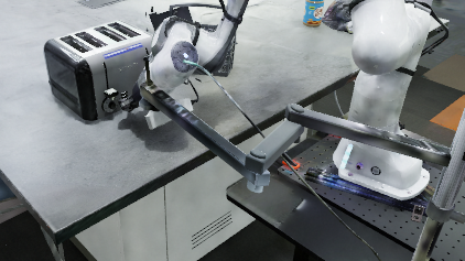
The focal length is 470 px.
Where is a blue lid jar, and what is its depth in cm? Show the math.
Pixel: (316, 8)
Endpoints: (311, 26), (314, 1)
Size in the image = sqrt((314 - 311)^2 + (26 - 1)^2) = 25 px
True size: about 9.9 cm
Distance = focal length * true size / size in the image = 470 * 9.9 / 25 = 186.1 cm
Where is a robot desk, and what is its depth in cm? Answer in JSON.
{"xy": [428, 246], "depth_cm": 83.1}
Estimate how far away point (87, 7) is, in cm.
213.5
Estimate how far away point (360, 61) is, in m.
0.932
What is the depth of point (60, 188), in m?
1.090
